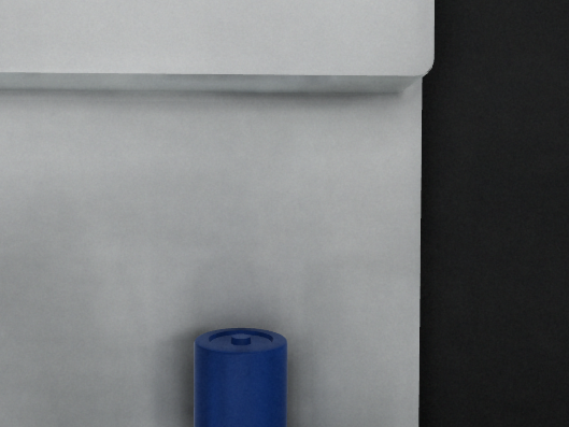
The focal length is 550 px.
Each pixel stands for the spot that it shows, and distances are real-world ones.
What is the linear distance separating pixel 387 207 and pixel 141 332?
4.7 centimetres

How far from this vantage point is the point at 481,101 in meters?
0.102

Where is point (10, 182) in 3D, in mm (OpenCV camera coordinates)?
(-47, -5, 91)

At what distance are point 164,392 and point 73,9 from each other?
63mm

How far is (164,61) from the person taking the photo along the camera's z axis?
0.078 meters

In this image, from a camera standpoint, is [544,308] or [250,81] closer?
[250,81]

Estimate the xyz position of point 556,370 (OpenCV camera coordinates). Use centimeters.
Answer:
(4.9, 2.8, 10.4)

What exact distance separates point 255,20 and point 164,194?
33 mm

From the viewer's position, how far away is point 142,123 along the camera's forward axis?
0.092 meters

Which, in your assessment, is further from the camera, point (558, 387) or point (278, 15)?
point (558, 387)

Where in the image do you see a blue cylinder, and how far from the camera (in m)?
(224, 420), 0.080 m

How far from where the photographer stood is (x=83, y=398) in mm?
93

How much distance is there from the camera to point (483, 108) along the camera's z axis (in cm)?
10.2

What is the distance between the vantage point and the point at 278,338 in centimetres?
8.8

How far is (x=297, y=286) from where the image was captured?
3.73 inches

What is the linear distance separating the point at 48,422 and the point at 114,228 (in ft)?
0.115

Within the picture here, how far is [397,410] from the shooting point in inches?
3.80
